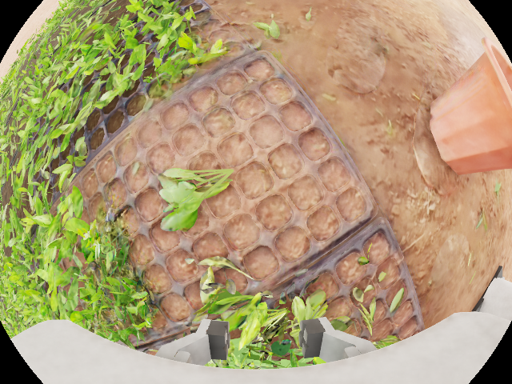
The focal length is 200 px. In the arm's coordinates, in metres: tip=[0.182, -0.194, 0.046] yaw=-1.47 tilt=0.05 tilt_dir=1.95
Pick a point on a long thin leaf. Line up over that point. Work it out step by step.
Long thin leaf: pixel (227, 265)
Spot straight below the gripper: (265, 268)
Error right in the image ~ -0.042 m
Error up in the image ~ 0.005 m
Image right, in the arm's axes = (cos(yaw), sin(yaw)) = (cos(-1.47), sin(-1.47)) = (0.101, -0.995)
Image up, in the arm's axes = (-sin(yaw), cos(yaw)) = (0.995, 0.101)
Move = error right * image right + error up * image up = -0.042 * (0.101, -0.995) + 0.005 * (0.995, 0.101) = (0.001, 0.042) m
Goal = tip + move = (0.182, -0.194) + (0.001, 0.042) = (0.183, -0.152) m
Length of the move = sqrt(0.001**2 + 0.042**2) = 0.042 m
Already lined up (within 0.02 m)? 0.042 >= 0.02, so no
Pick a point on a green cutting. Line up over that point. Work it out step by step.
Green cutting: pixel (188, 212)
Spot straight below the gripper: (265, 268)
Error right in the image ~ -0.083 m
Error up in the image ~ 0.065 m
Image right, in the arm's axes = (cos(yaw), sin(yaw)) = (cos(-1.47), sin(-1.47)) = (0.101, -0.995)
Image up, in the arm's axes = (-sin(yaw), cos(yaw)) = (0.995, 0.101)
Move = error right * image right + error up * image up = -0.083 * (0.101, -0.995) + 0.065 * (0.995, 0.101) = (0.056, 0.089) m
Goal = tip + move = (0.182, -0.194) + (0.056, 0.089) = (0.238, -0.105) m
Length of the move = sqrt(0.056**2 + 0.089**2) = 0.105 m
Already lined up (within 0.02 m)? 0.105 >= 0.02, so no
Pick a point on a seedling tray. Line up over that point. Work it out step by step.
Seedling tray: pixel (198, 51)
Spot straight below the gripper: (265, 268)
Error right in the image ~ -0.086 m
Error up in the image ~ 0.272 m
Image right, in the arm's axes = (cos(yaw), sin(yaw)) = (cos(-1.47), sin(-1.47)) = (0.101, -0.995)
Image up, in the arm's axes = (-sin(yaw), cos(yaw)) = (0.995, 0.101)
Move = error right * image right + error up * image up = -0.086 * (0.101, -0.995) + 0.272 * (0.995, 0.101) = (0.262, 0.113) m
Goal = tip + move = (0.182, -0.194) + (0.262, 0.113) = (0.444, -0.081) m
Length of the move = sqrt(0.262**2 + 0.113**2) = 0.285 m
Already lined up (within 0.02 m)? 0.285 >= 0.02, so no
